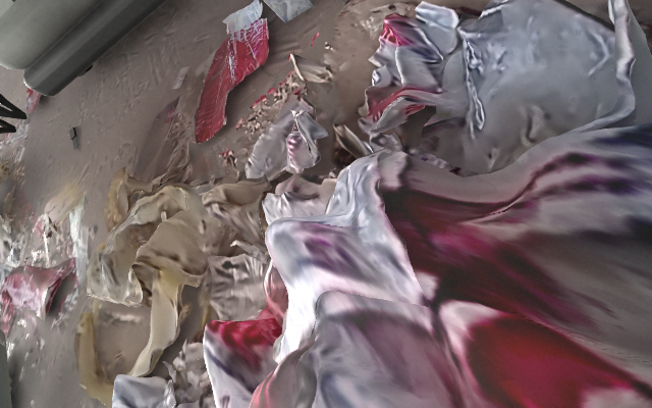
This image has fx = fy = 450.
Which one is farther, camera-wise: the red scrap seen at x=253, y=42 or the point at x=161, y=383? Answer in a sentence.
The red scrap seen at x=253, y=42 sits farther back.
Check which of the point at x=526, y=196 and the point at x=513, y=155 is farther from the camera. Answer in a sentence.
It would be the point at x=513, y=155.
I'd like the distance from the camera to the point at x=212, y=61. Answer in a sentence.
I'd estimate 72.0cm.
